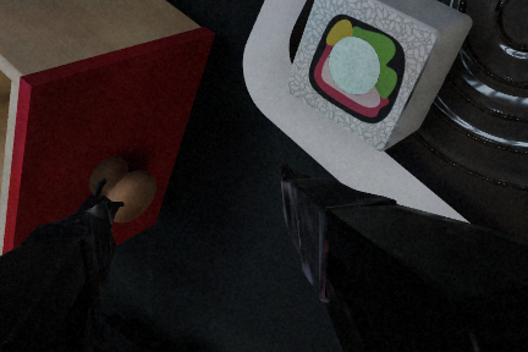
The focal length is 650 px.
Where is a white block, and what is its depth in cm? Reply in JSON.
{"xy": [388, 91], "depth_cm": 16.9}
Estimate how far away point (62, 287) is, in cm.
10.5
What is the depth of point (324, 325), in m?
0.291
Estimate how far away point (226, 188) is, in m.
0.304
